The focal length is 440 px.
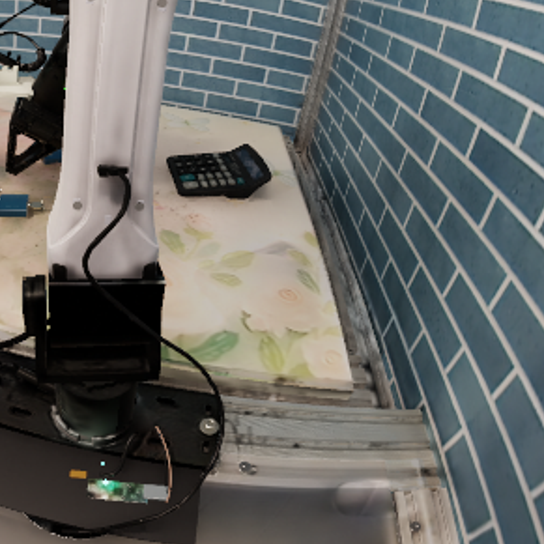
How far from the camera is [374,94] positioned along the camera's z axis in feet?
2.091

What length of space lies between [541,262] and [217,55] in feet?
2.625

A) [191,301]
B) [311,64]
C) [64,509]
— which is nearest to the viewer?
[64,509]

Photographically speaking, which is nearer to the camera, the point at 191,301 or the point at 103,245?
the point at 103,245

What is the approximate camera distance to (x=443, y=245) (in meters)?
0.438

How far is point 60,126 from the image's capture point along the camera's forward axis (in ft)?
1.294

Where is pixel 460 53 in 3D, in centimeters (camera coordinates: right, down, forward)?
(21.7, -22.1, 40.8)

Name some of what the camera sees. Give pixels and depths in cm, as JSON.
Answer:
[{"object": "black calculator", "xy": [195, 172], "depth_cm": 64.8}]

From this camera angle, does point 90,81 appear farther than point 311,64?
No

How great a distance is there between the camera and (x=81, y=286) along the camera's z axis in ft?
0.731

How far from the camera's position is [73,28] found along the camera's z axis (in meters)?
0.158

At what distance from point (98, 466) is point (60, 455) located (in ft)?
0.096

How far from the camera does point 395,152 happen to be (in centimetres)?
56.2

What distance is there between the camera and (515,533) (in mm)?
264

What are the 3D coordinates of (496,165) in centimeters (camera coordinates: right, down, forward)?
(20.9, -8.6, 36.1)

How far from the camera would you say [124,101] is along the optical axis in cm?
18.2

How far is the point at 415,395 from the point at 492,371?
12.5 centimetres

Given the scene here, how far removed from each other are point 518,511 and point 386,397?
22.5 centimetres
